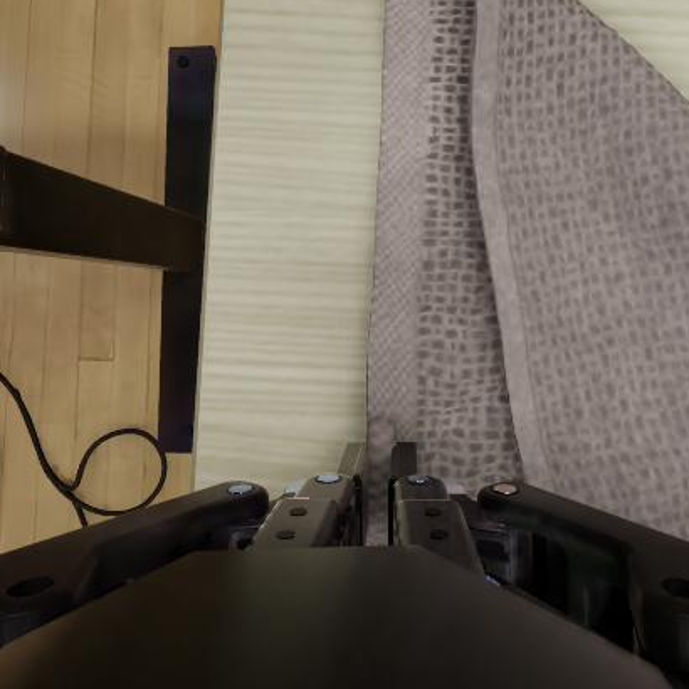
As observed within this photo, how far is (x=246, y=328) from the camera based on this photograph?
20.0 cm

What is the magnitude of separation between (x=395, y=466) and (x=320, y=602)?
116 millimetres

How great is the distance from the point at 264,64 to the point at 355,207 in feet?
0.20

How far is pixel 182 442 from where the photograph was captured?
2.933ft

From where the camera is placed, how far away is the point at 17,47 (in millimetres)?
971

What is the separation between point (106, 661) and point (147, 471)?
1.00 metres

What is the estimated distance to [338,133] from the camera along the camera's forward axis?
0.624ft

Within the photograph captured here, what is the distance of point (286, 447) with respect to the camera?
0.20m

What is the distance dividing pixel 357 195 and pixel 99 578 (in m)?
0.13

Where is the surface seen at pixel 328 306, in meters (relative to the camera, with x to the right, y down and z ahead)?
(-0.004, -0.015, 0.195)

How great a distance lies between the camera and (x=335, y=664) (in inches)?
1.29

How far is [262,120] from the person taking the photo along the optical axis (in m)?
0.19

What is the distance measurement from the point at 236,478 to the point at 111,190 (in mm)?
519

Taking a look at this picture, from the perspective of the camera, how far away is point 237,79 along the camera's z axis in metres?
0.20

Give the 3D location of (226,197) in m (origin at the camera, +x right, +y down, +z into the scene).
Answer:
(-0.040, -0.053, 0.198)

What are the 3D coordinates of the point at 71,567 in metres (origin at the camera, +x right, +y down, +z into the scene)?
(-0.041, 0.032, 0.099)

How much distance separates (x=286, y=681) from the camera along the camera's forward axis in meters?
0.03
